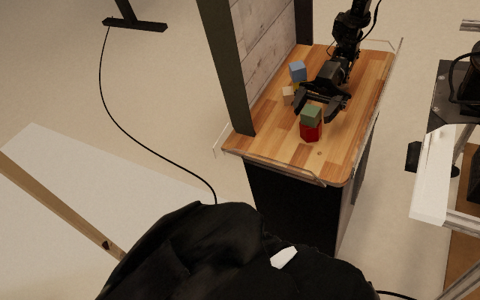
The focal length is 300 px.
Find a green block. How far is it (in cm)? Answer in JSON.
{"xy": [311, 116], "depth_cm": 53.4}
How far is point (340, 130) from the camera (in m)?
0.59
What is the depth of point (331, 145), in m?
0.57
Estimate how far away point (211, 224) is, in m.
0.49
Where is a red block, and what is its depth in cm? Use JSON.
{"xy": [306, 136], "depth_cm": 57.0}
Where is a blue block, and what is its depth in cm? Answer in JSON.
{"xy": [298, 71], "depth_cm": 59.6}
